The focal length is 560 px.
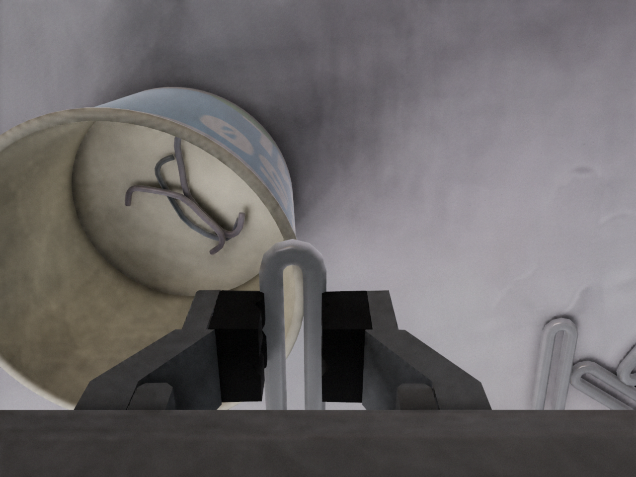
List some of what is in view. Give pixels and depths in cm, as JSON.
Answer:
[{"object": "grey oval link", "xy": [565, 368], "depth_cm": 23.8}, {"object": "single hook", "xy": [165, 193], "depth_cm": 20.0}]

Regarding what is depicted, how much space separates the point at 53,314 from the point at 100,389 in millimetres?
107

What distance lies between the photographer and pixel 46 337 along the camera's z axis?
17.6cm

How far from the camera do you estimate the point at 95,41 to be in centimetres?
18.9

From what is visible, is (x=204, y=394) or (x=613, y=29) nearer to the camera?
(x=204, y=394)

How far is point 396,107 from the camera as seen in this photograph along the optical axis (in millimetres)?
197

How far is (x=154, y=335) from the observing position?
201 millimetres

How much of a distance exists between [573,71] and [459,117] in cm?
4.0

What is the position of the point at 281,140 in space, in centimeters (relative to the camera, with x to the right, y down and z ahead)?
(-1.3, -3.5, 20.2)

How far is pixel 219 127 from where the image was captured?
155 millimetres

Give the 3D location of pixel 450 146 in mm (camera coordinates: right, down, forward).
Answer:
(48, -33, 202)

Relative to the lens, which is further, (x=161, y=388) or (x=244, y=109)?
(x=244, y=109)

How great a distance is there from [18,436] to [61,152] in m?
0.137

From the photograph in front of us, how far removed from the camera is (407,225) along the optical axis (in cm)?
21.6

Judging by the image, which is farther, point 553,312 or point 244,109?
point 553,312

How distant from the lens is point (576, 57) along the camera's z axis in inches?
7.43

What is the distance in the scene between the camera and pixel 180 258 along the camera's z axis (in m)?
0.216

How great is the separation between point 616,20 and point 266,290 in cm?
15.1
